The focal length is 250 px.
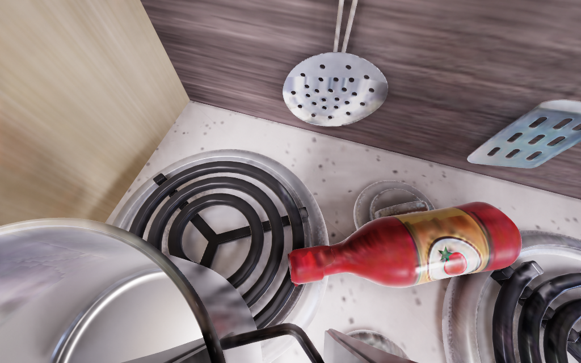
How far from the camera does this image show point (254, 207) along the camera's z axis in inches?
6.27

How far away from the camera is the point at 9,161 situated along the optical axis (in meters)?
0.105

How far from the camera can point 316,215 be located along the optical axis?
15.3cm

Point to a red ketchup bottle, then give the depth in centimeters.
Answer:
[371,248], 11.7 centimeters

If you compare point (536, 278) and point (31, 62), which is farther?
point (536, 278)

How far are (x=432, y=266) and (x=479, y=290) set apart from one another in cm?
4.4

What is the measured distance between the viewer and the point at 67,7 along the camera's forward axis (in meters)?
0.110

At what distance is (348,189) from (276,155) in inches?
2.27

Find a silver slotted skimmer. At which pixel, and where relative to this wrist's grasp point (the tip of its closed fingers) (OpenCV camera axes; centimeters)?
(340,118), offset (3.6, -9.1, 7.8)

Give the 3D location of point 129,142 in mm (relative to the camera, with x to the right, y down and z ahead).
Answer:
(-106, -26, 162)

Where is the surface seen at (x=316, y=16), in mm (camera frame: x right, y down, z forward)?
(12, -79, 119)

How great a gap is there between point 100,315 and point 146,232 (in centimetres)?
5.2

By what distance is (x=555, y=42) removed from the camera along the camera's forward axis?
98 millimetres

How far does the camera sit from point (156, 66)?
0.166m

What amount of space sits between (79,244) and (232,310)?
5.0cm

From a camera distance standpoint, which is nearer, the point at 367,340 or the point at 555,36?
the point at 555,36

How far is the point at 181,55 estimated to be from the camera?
169 millimetres

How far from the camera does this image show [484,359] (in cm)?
12.2

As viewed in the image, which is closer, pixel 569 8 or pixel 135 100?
pixel 569 8

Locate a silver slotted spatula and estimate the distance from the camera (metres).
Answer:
[555, 106], 0.106 metres
